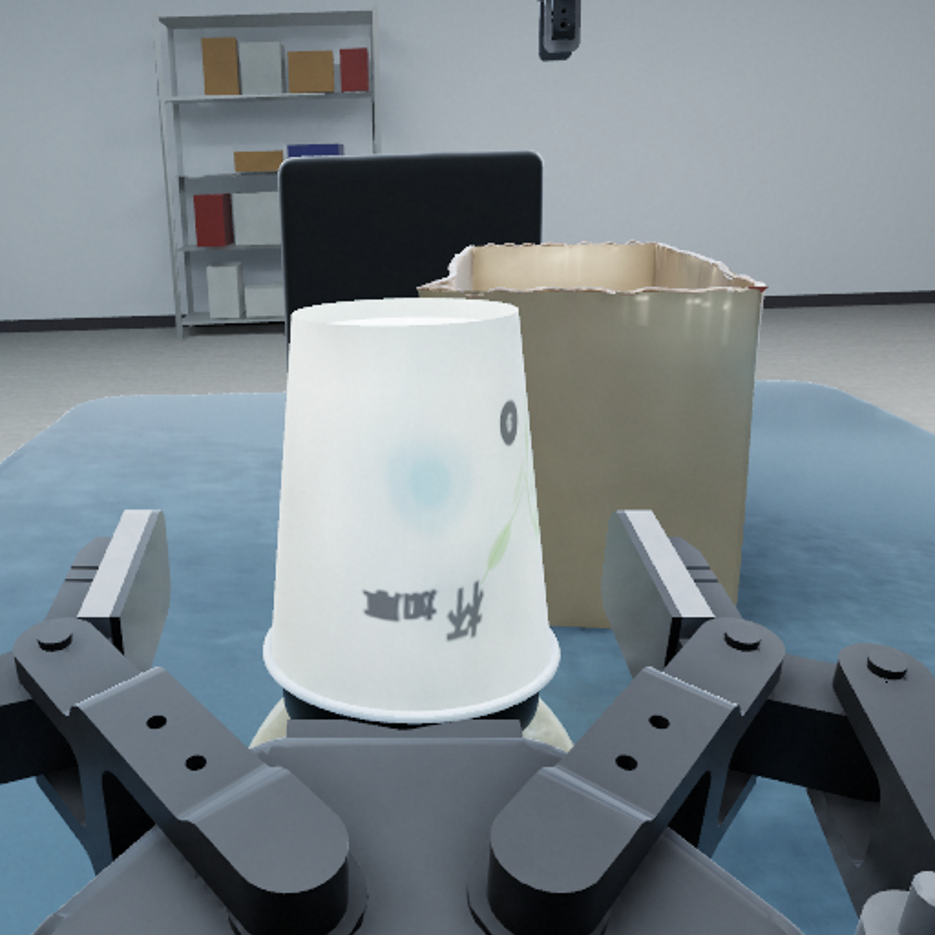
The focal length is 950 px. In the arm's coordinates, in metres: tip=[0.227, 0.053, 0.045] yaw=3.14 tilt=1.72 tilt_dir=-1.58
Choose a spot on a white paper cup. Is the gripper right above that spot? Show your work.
White paper cup: pixel (439, 402)
Spot straight below the gripper: (392, 834)
Gap right in the image ≈ 0.012 m
Gap up in the image ≈ 0.014 m
Image right, in the arm's axes = (cos(yaw), sin(yaw)) = (cos(3.14), sin(3.14)) = (-1.000, 0.002)
Image up, in the arm's axes = (-sin(yaw), cos(yaw)) = (-0.002, -1.000)
Move = gap right × image right + gap up × image up = 0.012 × (-1.000, 0.002) + 0.014 × (-0.002, -1.000) = (-0.012, -0.014) m
New position = tip + move = (0.227, 0.053) + (-0.012, -0.014) = (0.215, 0.039) m
Distance to move = √((-0.012)² + (-0.014)²) = 0.018 m
Lined up (within 0.02 m)? 0.018 < 0.02, so yes
